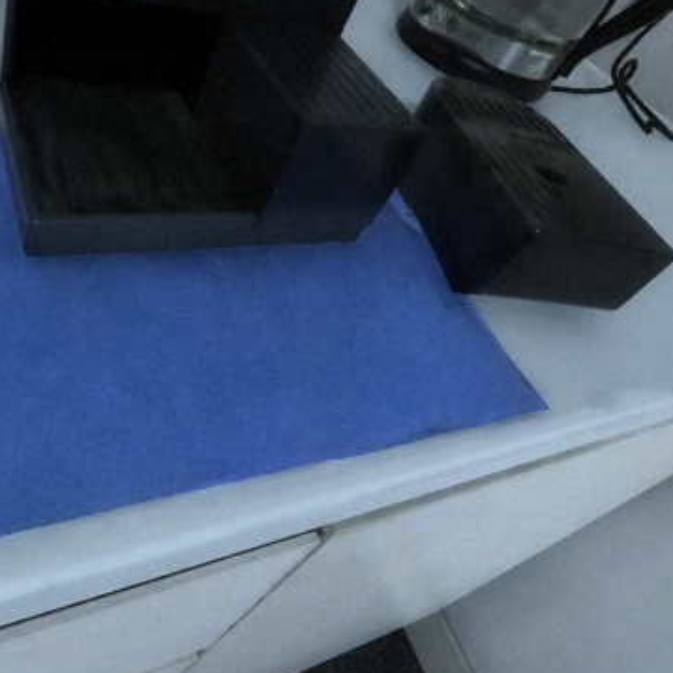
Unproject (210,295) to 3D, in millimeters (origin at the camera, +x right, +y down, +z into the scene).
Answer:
(-57, -20, 251)

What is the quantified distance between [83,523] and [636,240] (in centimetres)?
28.6

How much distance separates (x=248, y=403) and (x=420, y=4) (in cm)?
49.7

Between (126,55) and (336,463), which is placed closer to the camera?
(336,463)

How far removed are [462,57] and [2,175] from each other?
17.79 inches

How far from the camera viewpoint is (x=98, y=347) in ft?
0.686

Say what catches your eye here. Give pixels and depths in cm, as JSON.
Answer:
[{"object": "blue mat", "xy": [254, 390], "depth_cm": 23.1}, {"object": "black coffee machine", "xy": [130, 19], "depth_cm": 29.6}, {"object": "black drip tray", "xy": [505, 216], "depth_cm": 30.0}]

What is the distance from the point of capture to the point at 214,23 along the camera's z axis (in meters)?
0.271

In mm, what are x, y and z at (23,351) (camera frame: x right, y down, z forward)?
(-110, 4, 194)

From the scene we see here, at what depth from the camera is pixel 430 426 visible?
10.34 inches

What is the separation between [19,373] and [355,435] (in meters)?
0.125

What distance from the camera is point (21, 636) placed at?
201 mm

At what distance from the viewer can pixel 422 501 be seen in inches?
11.96

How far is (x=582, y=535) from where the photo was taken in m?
0.934

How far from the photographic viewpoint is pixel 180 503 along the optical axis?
0.193m

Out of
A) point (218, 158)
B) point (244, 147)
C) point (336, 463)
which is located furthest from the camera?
point (218, 158)

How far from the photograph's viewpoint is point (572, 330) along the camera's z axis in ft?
1.185
